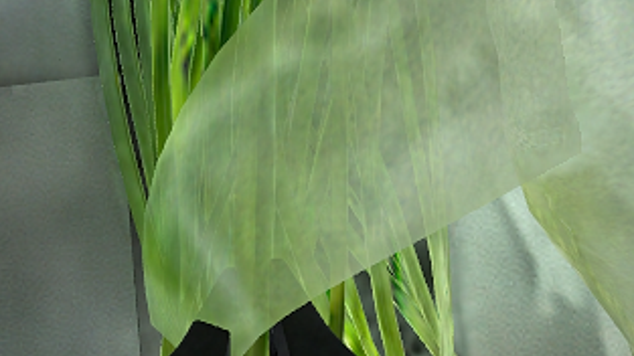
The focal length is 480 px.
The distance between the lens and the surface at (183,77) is 12.5 centimetres.
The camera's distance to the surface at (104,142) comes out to 17.1 centimetres.
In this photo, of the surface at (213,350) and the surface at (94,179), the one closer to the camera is the surface at (213,350).
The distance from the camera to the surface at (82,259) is 17.1 centimetres.
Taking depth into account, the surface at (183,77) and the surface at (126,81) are 5.6 centimetres apart.
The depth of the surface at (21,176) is 16.6 centimetres.
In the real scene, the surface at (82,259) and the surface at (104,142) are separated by 4.4 centimetres, point to point.
